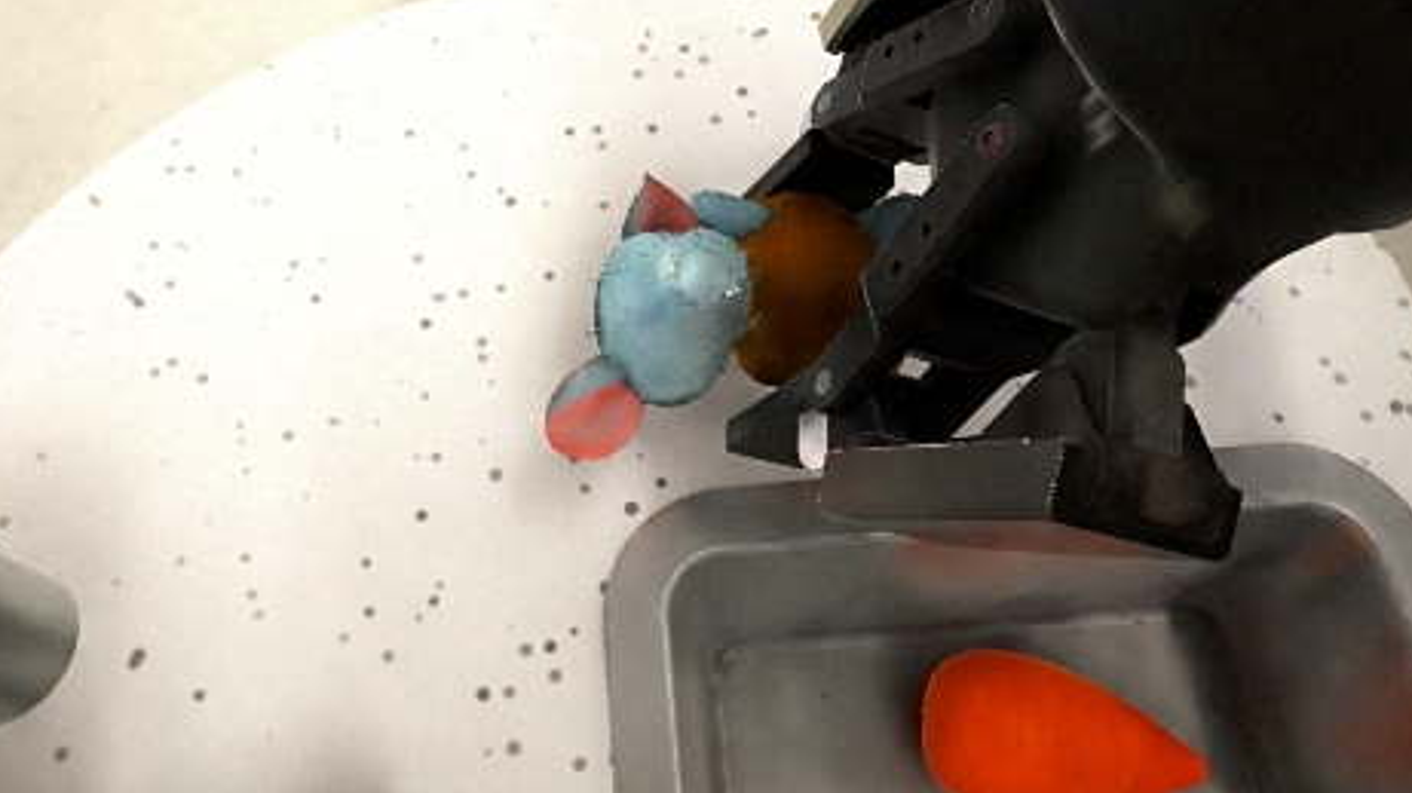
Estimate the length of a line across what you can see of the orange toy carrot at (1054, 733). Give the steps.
Real span ≈ 6.2 cm
Edge pixels: (922, 733), (1169, 733)
Span in the image = 1169 − 922 = 247 px
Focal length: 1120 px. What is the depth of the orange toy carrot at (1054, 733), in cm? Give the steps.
Depth = focal length × real span / span in the image = 1120 × 6.2 / 247 = 28.1 cm
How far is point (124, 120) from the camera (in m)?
1.028
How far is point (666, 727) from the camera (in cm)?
23.7
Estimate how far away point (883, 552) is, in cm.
26.3
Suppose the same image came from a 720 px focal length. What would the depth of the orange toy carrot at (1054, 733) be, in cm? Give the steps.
Depth = focal length × real span / span in the image = 720 × 6.2 / 247 = 18.1 cm
